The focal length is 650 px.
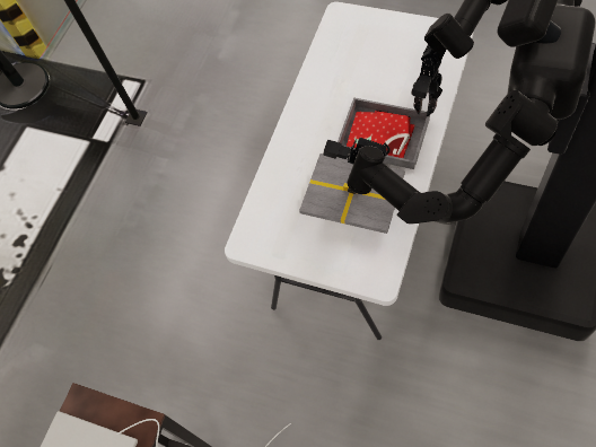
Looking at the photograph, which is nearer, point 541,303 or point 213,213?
point 541,303

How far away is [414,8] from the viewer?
359.7 centimetres

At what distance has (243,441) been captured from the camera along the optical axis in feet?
8.59

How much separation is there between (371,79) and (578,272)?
1097 millimetres

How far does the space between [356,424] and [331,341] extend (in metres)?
0.36

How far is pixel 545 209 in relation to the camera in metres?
2.20

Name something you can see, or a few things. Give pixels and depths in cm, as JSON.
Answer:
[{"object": "box", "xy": [365, 104], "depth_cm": 237.2}]

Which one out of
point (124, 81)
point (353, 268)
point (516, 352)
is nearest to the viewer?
point (353, 268)

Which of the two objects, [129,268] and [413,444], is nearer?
[413,444]

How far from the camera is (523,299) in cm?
249.4

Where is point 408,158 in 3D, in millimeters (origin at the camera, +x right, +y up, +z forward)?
(386, 227, 2267)

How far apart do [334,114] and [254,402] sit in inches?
48.20

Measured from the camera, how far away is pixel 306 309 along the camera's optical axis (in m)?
2.85

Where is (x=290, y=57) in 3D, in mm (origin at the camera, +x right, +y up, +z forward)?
(-40, 911, 3538)

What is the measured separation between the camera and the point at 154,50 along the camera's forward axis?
3681mm

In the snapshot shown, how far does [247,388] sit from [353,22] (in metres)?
1.57

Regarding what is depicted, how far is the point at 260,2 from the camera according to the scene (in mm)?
3757

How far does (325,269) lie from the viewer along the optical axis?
2.11 m
